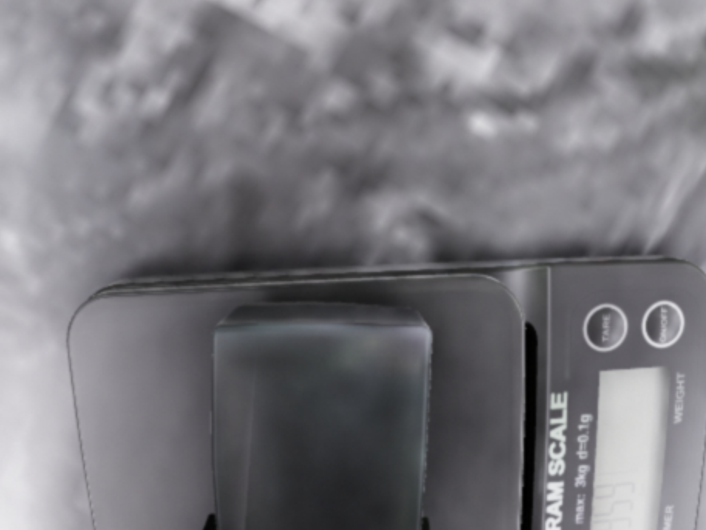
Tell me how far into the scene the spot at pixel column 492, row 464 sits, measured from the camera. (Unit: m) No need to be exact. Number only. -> 0.20
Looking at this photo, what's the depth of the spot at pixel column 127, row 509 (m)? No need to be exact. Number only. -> 0.20
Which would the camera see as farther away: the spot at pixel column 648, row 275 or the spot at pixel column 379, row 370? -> spot at pixel column 648, row 275
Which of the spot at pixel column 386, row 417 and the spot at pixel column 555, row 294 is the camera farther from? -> spot at pixel column 555, row 294
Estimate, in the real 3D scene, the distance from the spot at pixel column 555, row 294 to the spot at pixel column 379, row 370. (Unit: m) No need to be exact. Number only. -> 0.08
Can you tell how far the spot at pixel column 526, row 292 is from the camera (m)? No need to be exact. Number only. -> 0.20
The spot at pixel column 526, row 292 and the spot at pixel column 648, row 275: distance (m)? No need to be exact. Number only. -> 0.04
